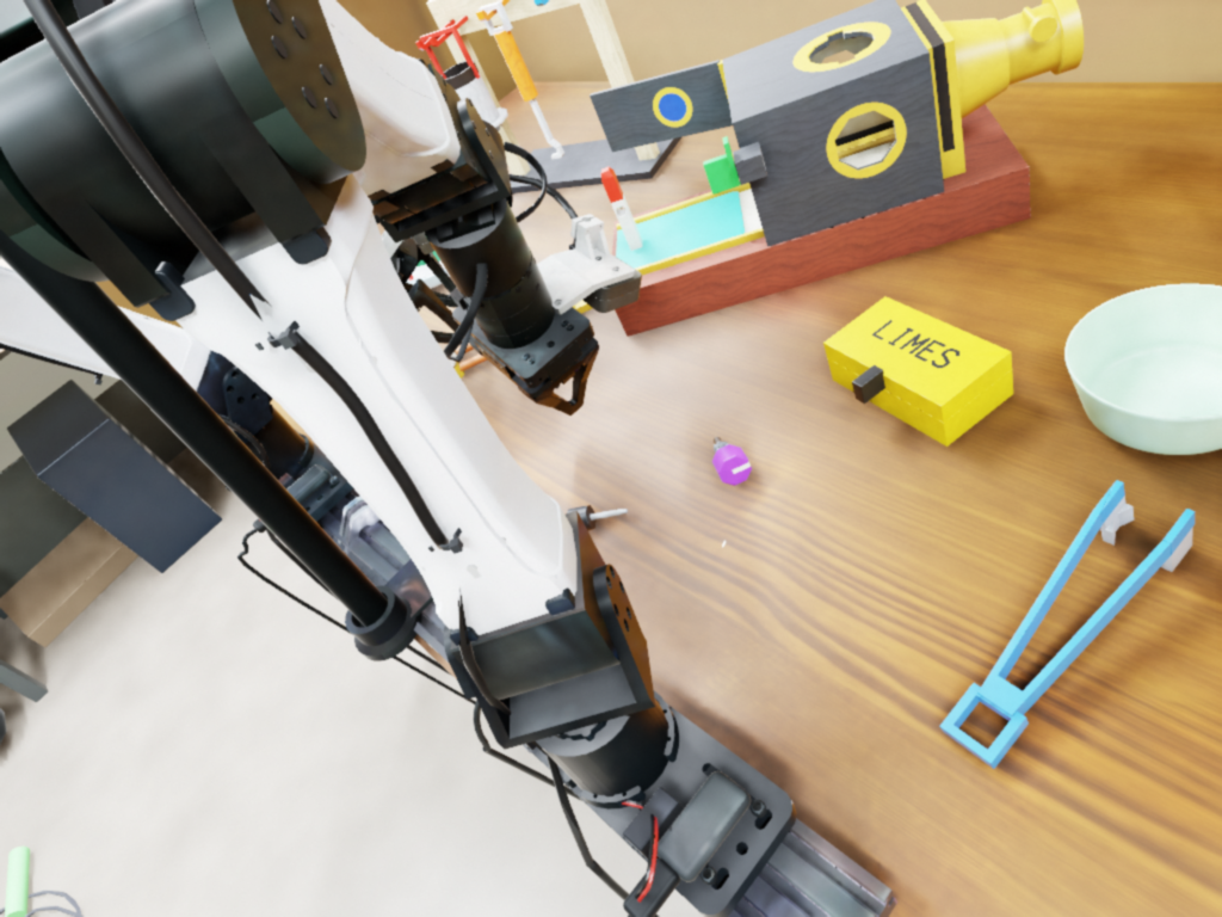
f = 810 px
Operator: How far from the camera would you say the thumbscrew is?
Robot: Roughly 597 mm.
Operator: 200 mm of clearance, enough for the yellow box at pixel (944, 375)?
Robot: Yes.
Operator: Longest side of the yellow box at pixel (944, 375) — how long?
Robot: Roughly 125 mm.
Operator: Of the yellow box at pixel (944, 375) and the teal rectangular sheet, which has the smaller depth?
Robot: The yellow box.
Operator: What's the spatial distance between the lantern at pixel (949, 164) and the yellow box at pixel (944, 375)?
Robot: Roughly 236 mm.
